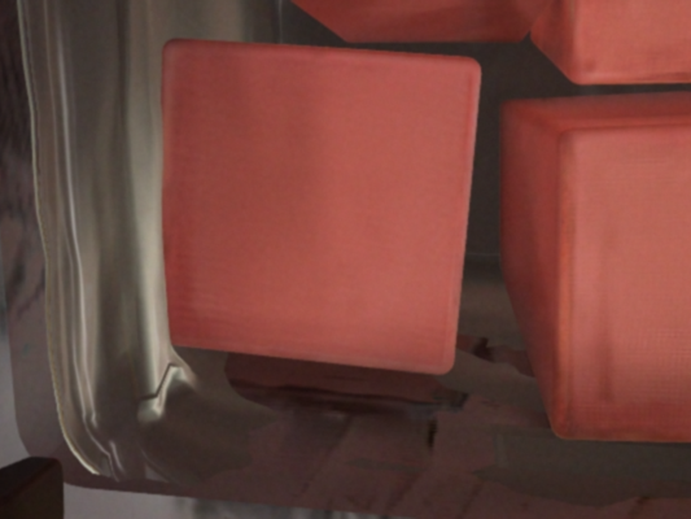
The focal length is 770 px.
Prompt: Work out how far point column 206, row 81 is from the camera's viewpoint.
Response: 21.1 cm.

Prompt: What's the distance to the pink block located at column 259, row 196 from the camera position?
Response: 21.6 cm.

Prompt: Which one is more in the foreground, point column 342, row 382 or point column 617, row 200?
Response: Point column 617, row 200.

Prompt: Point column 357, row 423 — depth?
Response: 22.6 cm.

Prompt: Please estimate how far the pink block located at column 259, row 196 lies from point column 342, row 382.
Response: 7.5 cm.

